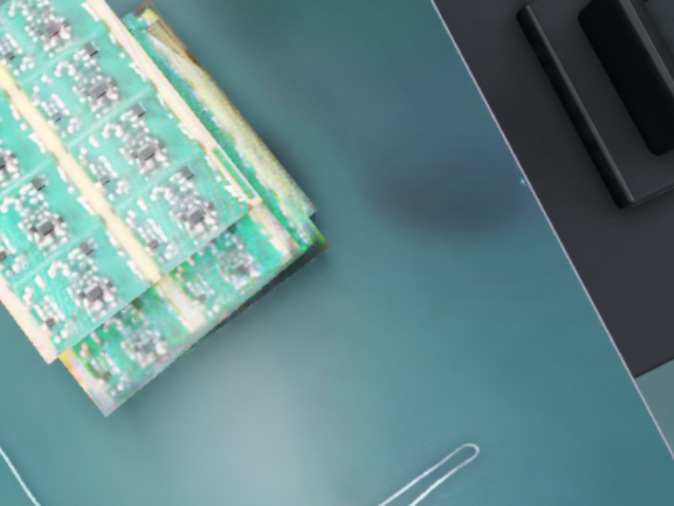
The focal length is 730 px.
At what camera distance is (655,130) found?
0.784m

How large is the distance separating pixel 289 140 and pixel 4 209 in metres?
0.130

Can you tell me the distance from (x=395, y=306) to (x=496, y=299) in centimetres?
4.6

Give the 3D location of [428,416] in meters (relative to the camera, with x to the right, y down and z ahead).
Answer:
(0.039, 0.071, 0.326)

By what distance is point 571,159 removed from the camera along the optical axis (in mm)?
830

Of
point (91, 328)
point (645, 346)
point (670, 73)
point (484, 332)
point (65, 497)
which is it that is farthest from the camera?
point (645, 346)

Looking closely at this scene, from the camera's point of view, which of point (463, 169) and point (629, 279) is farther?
point (629, 279)

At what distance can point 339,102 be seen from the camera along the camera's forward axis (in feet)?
1.114

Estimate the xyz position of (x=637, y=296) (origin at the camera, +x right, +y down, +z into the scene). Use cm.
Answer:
(32.0, 4.6, 81.8)

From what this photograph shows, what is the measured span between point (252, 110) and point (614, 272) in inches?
23.42

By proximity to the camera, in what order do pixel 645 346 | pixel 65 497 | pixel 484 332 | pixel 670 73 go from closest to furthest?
pixel 65 497 < pixel 484 332 < pixel 670 73 < pixel 645 346

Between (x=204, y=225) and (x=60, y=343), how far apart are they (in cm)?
6.7

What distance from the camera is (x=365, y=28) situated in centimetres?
34.6

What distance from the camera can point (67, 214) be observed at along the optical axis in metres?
0.263

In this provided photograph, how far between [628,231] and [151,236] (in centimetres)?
67.9

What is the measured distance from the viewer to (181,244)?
26.6cm

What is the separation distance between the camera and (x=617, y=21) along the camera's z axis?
761 millimetres

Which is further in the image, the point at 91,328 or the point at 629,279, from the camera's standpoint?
the point at 629,279

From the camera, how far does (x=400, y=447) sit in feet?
1.058

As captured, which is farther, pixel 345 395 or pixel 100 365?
pixel 345 395

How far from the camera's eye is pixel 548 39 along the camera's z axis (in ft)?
2.667

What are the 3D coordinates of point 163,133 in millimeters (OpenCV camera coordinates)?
(-65, -45, 271)

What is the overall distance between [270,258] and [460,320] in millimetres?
98
